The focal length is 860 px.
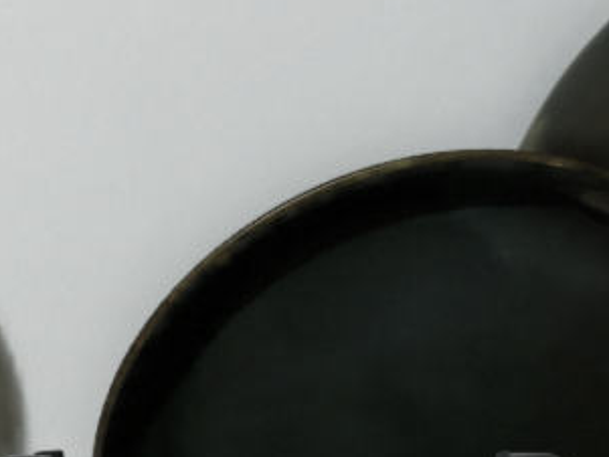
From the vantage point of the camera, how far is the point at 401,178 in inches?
9.45

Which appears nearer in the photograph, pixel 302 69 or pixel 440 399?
pixel 302 69

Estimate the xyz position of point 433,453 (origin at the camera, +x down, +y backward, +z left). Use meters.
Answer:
(0.075, -0.289, -0.043)

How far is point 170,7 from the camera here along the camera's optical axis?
23.3cm

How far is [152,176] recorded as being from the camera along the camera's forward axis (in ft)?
0.815

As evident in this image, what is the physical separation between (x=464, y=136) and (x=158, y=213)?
9.2 cm

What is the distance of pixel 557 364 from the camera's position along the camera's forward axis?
0.931ft

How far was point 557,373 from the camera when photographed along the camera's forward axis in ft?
0.934

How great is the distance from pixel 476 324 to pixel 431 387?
0.083 ft

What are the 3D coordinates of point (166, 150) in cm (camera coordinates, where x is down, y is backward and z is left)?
(-2.3, -24.6, 4.0)

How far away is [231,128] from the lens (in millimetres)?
247

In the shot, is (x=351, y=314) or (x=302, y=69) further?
(x=351, y=314)

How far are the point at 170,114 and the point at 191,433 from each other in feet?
0.344

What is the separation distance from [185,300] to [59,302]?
1.92 inches

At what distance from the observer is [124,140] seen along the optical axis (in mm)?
244

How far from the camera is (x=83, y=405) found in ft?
0.888

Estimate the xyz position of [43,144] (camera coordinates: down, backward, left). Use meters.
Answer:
(-0.024, -0.241, 0.075)

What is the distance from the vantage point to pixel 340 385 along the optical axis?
0.276 meters

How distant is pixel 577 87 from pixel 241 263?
0.330 ft

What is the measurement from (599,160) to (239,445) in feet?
0.460
